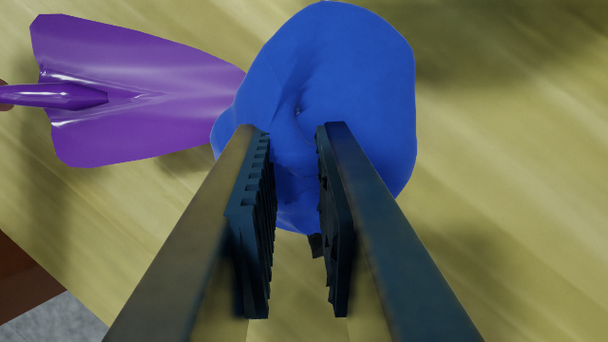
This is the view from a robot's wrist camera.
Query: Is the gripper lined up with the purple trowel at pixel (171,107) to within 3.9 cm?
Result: no
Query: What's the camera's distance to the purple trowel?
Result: It's 13.5 cm away.
